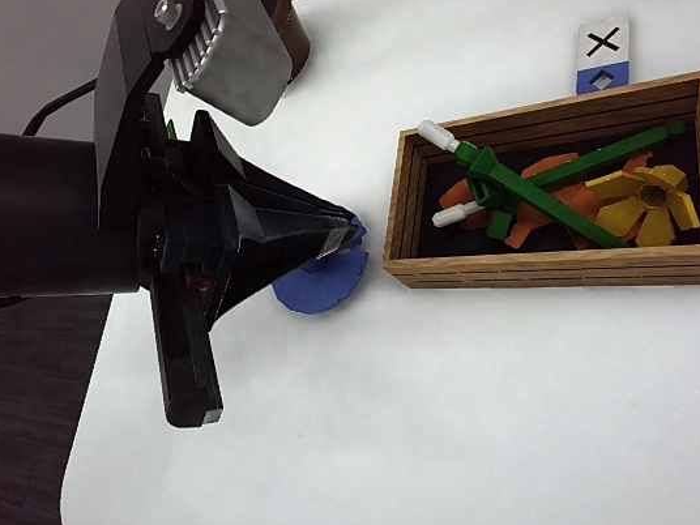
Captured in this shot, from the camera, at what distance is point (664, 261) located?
0.186 metres

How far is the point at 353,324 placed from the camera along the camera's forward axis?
11.14 inches

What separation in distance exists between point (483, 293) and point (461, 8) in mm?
200

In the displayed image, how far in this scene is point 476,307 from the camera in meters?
0.249

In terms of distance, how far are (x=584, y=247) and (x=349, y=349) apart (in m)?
0.134

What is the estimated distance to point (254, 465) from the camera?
28.4 cm

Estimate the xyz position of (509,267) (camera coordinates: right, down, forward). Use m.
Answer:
(0.071, 0.002, 0.215)

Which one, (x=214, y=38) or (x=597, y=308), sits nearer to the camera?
(x=214, y=38)

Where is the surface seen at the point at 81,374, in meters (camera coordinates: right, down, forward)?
(-0.835, 0.349, 1.513)

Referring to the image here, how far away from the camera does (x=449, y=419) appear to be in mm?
236

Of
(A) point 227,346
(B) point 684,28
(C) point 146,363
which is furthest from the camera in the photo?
(C) point 146,363

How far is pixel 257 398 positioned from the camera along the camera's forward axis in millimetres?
299

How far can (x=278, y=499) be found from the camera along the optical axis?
26.8 centimetres

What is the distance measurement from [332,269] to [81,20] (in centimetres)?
95.6

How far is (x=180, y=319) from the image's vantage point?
0.169 meters

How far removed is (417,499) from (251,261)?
0.137 metres

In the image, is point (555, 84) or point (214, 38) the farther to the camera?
point (555, 84)
